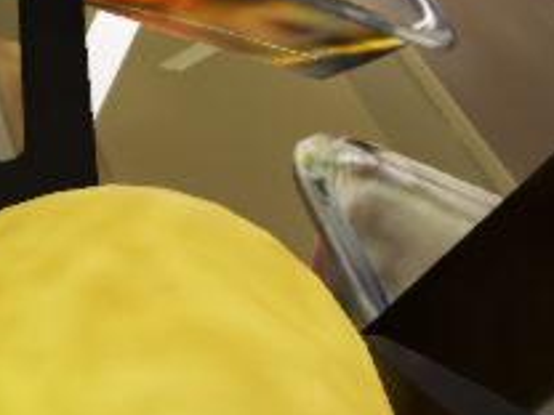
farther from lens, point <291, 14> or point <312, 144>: Point <291, 14>
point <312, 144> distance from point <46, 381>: 201 mm
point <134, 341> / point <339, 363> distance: 18 mm
